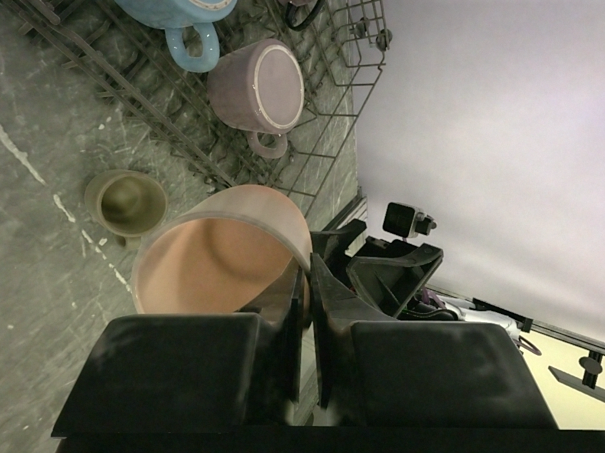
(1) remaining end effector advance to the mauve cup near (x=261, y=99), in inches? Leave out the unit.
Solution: 8.7
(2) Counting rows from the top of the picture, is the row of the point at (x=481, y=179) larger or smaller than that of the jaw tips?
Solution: smaller
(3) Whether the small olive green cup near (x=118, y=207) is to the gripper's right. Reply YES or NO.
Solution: NO
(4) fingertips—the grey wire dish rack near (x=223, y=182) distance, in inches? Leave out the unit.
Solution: 7.7
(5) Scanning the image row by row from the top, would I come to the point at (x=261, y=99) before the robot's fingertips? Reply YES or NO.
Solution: YES
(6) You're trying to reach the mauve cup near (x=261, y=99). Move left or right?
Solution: left
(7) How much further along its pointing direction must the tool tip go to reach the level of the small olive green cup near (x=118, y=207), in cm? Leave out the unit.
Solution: 11.7
